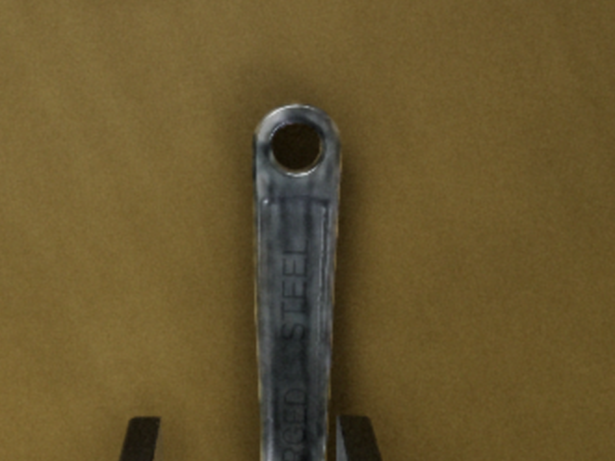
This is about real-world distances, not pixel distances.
The straight-line distance between pixel <599, 129> and pixel <333, 192> is 5.3 cm.
From where the picture was taken, pixel <599, 129> is about 19.3 cm away.
The direct distance between pixel <554, 428> and pixel <602, 448> works out to 1.2 cm.
From the viewpoint of this photo, pixel <132, 129> is 18.9 cm away.
